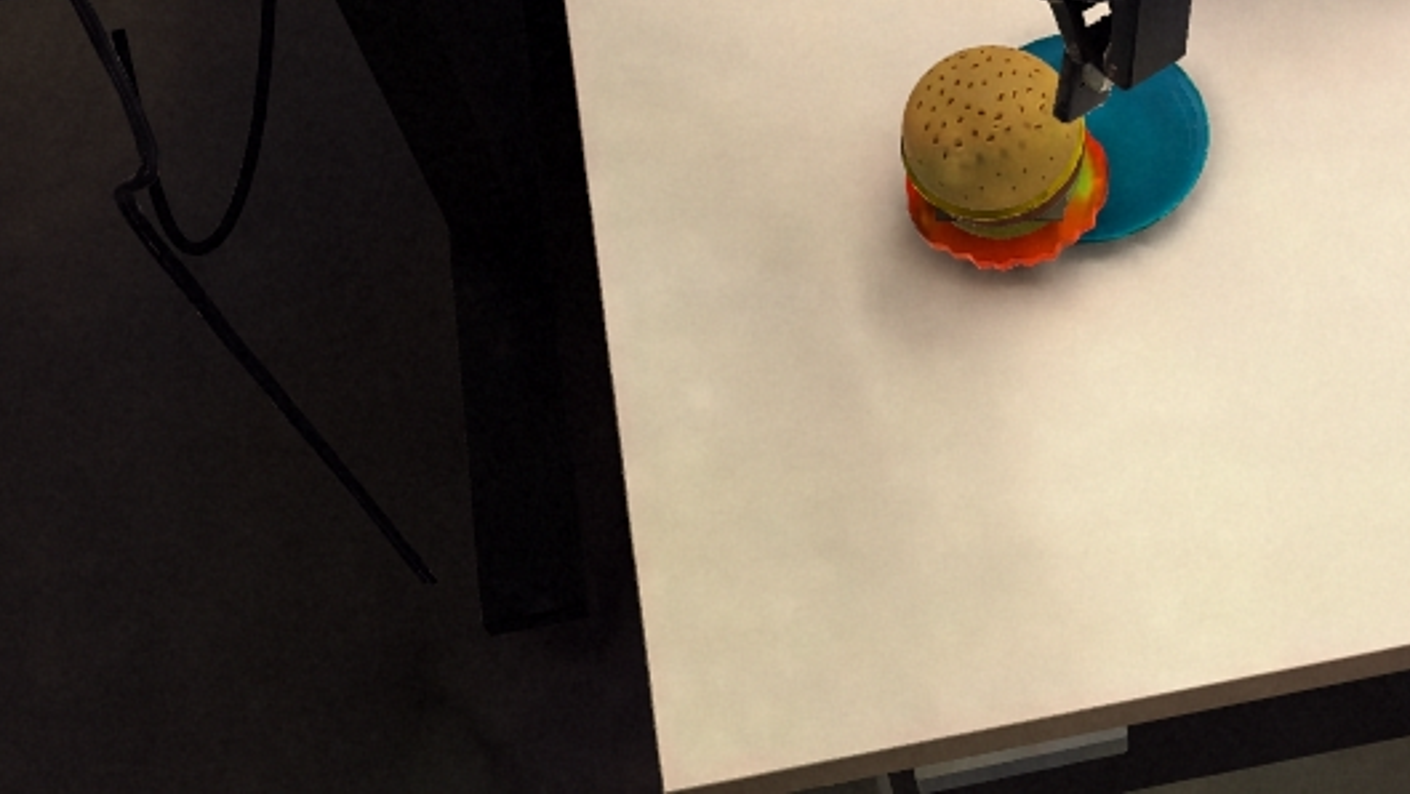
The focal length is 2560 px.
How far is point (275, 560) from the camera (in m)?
1.823
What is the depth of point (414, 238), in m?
1.951
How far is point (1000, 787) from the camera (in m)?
1.670
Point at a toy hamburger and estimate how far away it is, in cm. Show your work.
Pixel: (976, 201)
Opposite edges: (988, 45), (1019, 263)
Size in the image = √((1019 − 988)² + (263 − 45)²) = 220 px
Real size ≈ 8.4 cm
Depth = focal length × real size ÷ size in the image = 2560 × 8.4 ÷ 220 = 97.7 cm
